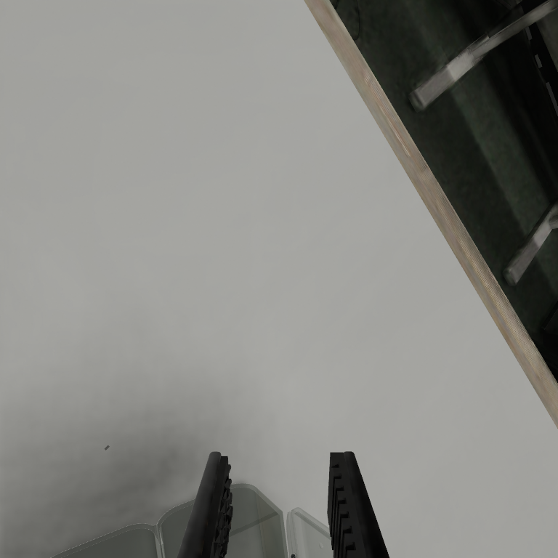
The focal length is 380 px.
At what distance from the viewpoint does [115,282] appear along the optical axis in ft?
0.70

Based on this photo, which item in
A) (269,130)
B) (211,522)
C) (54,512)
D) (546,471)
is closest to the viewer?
(211,522)

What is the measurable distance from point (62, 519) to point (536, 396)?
0.45 m

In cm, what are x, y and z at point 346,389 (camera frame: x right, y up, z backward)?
(5.1, -8.4, -28.7)

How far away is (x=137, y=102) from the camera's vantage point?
0.741ft

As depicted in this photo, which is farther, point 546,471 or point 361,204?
point 546,471

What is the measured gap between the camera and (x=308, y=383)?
27.1 centimetres

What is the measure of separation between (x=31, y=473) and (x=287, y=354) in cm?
15.7

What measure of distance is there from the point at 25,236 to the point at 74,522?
0.15m

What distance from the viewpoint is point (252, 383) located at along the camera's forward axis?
251 millimetres

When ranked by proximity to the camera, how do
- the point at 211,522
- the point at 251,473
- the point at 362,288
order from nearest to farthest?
1. the point at 211,522
2. the point at 251,473
3. the point at 362,288

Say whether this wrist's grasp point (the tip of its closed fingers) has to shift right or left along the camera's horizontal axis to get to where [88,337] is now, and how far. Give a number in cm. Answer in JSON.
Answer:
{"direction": "left", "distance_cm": 10.5}

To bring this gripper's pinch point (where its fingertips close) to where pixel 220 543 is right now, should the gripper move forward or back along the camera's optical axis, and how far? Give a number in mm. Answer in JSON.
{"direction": "back", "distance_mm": 21}

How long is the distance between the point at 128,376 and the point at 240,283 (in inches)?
3.45

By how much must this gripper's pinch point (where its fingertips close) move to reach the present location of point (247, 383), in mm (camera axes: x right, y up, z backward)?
(-22, -5, -131)

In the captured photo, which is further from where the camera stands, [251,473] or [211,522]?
[251,473]

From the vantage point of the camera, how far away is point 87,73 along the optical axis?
0.21m

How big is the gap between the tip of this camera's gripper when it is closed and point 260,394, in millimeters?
137

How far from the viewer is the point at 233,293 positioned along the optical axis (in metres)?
0.25

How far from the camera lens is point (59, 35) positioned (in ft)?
0.68

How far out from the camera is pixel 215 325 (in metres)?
0.24

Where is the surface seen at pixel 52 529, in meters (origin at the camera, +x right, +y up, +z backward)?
(-0.116, -0.128, -0.193)

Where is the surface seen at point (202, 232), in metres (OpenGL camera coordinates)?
(-0.049, 0.029, -0.240)

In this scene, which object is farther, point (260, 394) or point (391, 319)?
point (391, 319)

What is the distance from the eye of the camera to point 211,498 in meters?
0.10

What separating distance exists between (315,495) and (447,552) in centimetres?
16.0

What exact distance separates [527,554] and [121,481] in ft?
1.37
